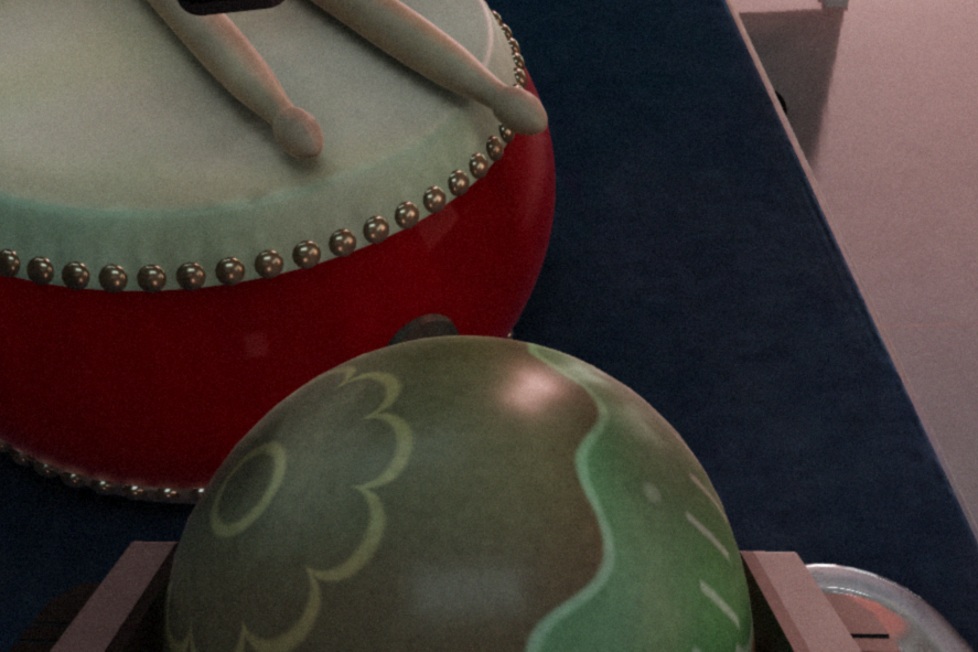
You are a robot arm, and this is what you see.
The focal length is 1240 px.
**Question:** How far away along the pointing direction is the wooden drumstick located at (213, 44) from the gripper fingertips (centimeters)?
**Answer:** roughly 26.3cm

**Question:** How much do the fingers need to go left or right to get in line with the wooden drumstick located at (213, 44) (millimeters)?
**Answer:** left 83mm

